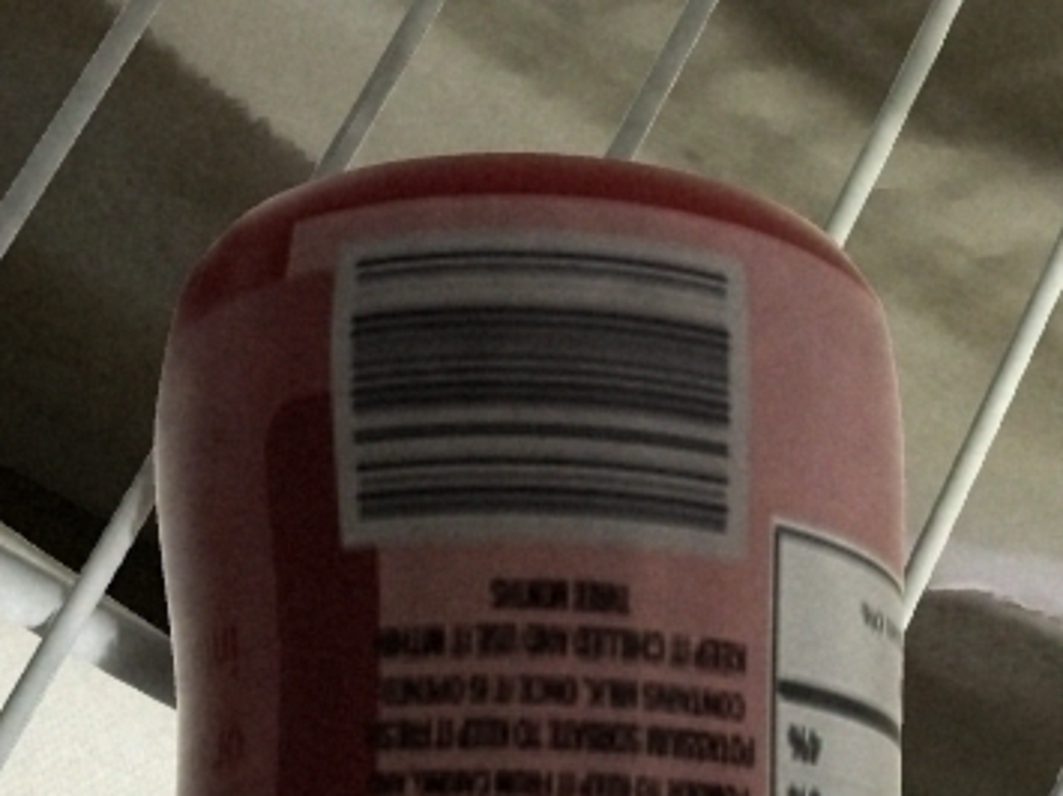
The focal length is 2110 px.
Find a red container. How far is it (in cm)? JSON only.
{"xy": [477, 740], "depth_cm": 14.8}
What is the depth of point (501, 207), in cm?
15.7
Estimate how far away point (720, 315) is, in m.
0.158
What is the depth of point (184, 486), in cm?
16.8
